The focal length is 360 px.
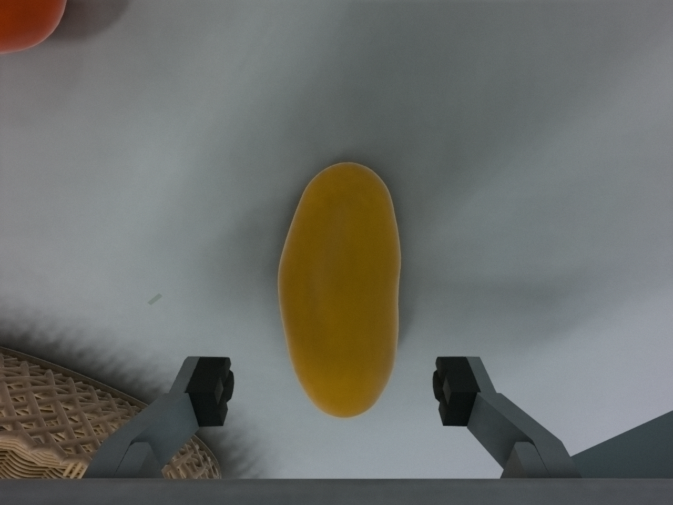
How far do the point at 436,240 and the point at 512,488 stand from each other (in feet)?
0.365

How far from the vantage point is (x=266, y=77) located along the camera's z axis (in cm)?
13.9

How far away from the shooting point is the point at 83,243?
0.177m

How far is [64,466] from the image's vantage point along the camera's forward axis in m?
0.263

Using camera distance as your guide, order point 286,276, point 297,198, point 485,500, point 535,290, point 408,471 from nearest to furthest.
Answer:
1. point 485,500
2. point 286,276
3. point 297,198
4. point 535,290
5. point 408,471

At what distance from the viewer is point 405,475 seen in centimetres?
28.4

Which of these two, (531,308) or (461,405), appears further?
(531,308)

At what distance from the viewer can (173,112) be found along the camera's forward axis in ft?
0.477

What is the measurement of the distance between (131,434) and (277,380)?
133 mm

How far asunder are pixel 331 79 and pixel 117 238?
12.7cm

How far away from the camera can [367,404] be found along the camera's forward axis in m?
0.173

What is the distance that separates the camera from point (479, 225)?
6.72 inches

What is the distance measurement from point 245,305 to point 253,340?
0.085ft

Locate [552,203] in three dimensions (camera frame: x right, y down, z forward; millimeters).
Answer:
(99, -22, 165)

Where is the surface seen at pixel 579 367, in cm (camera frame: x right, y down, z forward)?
(14.9, 7.0, 22.0)

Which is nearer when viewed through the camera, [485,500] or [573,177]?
[485,500]

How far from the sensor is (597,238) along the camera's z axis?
0.569ft

